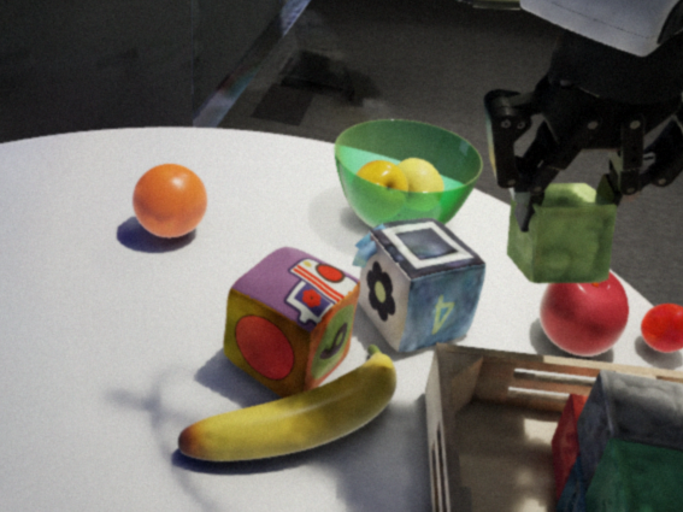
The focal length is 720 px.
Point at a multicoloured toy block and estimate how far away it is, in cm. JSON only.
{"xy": [296, 341], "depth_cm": 51.8}
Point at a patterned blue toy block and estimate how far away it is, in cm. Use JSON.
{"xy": [400, 295], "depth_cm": 58.2}
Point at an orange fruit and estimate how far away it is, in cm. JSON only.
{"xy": [154, 200], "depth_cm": 66.8}
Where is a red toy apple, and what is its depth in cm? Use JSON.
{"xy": [599, 328], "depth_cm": 59.3}
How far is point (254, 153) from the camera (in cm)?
87.6
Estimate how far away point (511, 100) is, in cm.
41.7
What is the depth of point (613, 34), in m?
0.304
